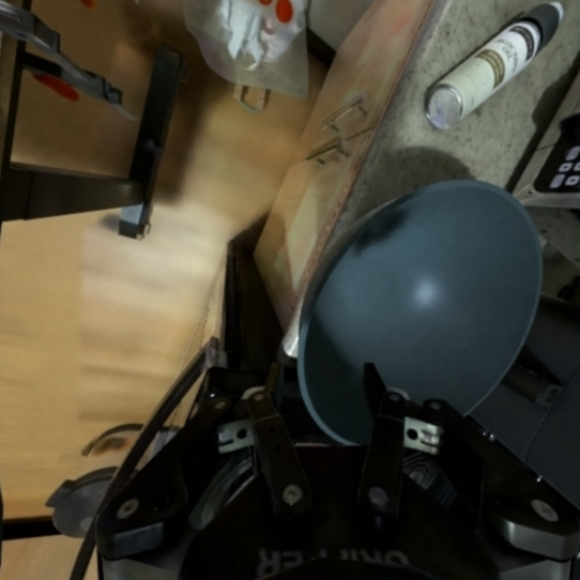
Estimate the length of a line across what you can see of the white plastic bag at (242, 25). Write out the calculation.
Real size ≈ 34.8 cm
Opposite edges: (191, 33), (304, 16)
Size in pixels = √((304 − 191)² + (33 − 16)²) = 114 px
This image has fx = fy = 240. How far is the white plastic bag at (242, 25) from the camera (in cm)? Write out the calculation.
Distance from the camera = focal length × real size ÷ size in pixels = 240 × 34.8 ÷ 114 = 73.3 cm
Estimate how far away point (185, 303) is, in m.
1.100
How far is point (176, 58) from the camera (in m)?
0.811
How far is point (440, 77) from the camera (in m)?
0.297
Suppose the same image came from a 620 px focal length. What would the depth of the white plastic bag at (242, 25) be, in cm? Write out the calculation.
Distance from the camera = focal length × real size ÷ size in pixels = 620 × 34.8 ÷ 114 = 189.3 cm
